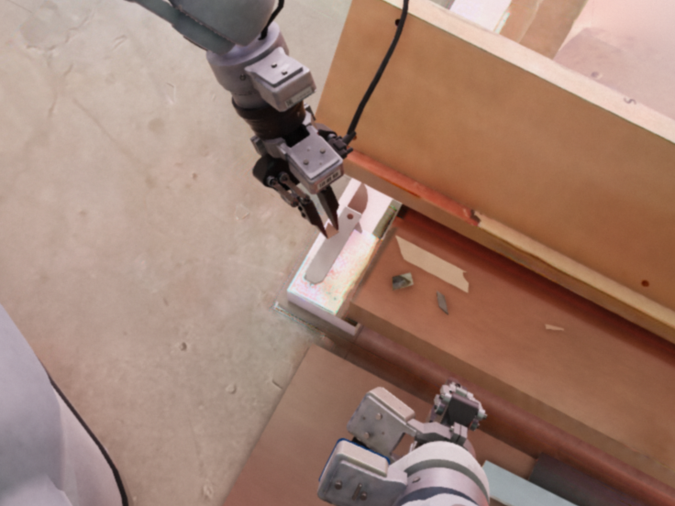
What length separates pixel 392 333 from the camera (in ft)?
3.978

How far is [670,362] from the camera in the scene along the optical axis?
117.6 cm

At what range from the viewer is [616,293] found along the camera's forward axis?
1154 mm

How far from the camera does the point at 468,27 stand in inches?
43.02

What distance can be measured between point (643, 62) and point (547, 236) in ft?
0.678

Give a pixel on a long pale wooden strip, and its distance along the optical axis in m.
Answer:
[558,260], 1.166 m

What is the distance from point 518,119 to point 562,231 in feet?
0.451

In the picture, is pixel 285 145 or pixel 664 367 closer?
pixel 285 145

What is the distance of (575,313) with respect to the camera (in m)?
1.191

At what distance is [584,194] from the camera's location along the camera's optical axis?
1.120 m

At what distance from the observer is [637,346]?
118.1cm

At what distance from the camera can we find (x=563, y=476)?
1208 millimetres

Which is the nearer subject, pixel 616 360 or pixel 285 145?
pixel 285 145

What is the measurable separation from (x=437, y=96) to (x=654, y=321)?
32.9 cm

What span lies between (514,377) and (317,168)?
32.0cm

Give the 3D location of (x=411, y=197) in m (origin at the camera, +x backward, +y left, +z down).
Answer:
(-1.189, -0.080, -0.060)

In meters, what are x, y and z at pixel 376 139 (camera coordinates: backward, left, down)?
(-1.190, -0.043, -0.124)

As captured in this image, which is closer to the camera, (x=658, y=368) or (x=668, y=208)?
(x=668, y=208)
